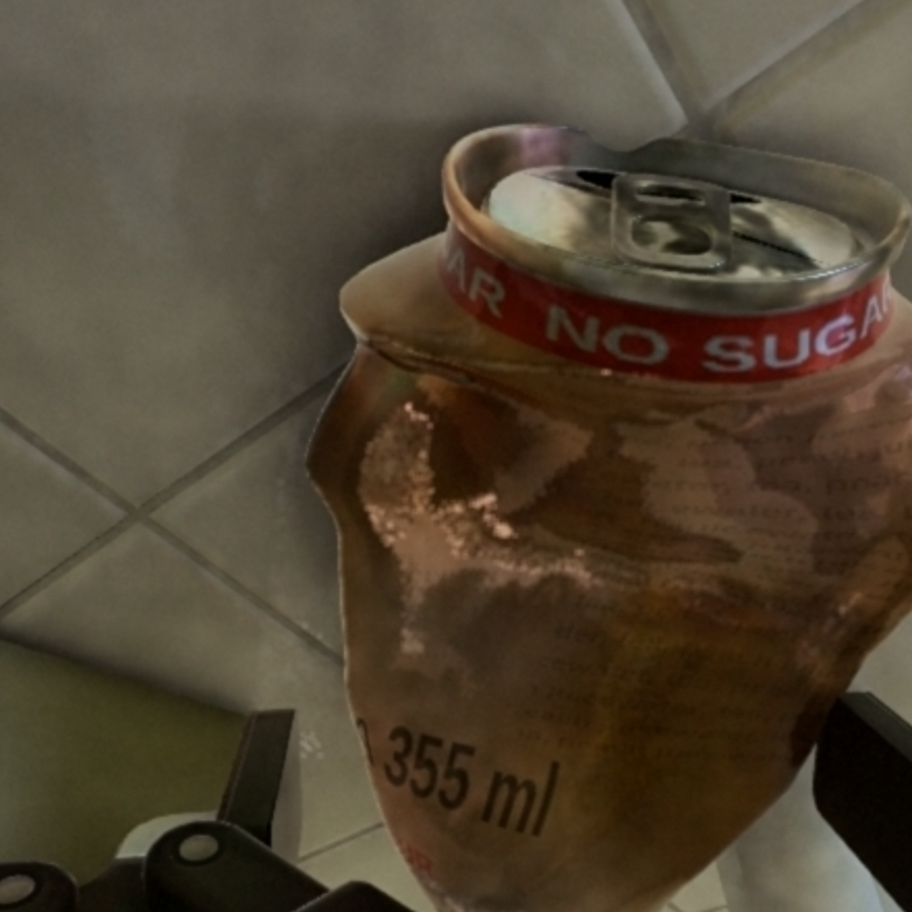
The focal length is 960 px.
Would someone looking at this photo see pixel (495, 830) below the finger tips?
Yes.

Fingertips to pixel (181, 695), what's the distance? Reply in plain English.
Something like 8.6 cm.

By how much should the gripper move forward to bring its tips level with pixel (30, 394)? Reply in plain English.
0.6 cm along the approach axis.

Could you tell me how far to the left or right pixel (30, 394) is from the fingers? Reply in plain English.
My estimate is 8.4 cm to the left.

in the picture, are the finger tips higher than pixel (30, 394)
No.

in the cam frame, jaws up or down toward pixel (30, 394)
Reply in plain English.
Looks like up.

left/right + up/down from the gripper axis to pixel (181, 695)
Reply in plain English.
Move 7.3 cm to the left and 1.1 cm down.

